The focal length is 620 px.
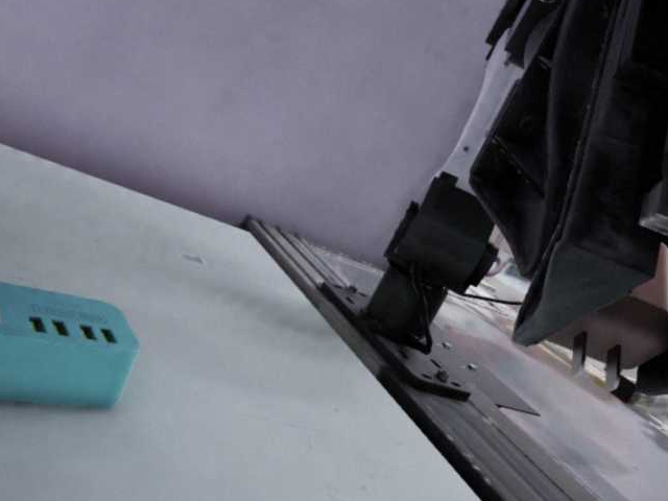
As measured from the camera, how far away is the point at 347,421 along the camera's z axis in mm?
392

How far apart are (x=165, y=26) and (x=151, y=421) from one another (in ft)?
1.759

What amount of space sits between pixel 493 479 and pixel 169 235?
36.4 cm

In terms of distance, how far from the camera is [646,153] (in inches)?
6.24

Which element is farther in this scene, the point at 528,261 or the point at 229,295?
the point at 229,295

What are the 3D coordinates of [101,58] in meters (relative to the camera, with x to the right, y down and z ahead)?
(-0.255, -0.210, 0.686)

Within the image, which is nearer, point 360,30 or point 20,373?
point 20,373

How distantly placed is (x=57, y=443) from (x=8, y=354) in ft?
0.135

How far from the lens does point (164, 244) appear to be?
560 mm

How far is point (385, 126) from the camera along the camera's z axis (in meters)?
0.869

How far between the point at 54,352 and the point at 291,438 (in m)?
0.137

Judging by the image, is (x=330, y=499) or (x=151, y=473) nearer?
(x=151, y=473)

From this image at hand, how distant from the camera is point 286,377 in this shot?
41.2 centimetres

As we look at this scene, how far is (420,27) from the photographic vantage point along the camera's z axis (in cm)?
83.4

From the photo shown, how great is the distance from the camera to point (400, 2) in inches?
31.86

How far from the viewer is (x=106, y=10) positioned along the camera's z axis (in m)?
0.671

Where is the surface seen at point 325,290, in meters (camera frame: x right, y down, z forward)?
(-0.009, 0.042, 0.648)
